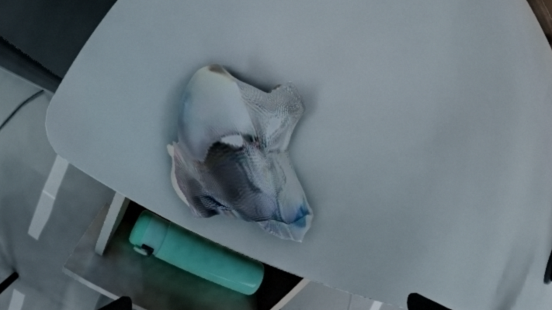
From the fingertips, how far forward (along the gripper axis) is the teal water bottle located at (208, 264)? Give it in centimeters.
30.9 centimeters
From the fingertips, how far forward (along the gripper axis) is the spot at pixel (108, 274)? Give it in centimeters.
22.8 centimeters
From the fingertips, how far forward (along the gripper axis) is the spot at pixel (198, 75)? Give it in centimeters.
7.7 centimeters
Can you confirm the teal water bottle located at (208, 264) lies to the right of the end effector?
No
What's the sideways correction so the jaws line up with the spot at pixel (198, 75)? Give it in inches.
Left 1.6 inches
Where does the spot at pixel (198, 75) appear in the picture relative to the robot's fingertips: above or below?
Above
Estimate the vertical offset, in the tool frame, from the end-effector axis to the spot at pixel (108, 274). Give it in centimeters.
Down 15.3 centimeters
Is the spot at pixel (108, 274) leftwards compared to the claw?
Yes
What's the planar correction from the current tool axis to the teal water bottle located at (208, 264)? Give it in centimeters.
Left 8.8 centimeters; down 16.5 centimeters
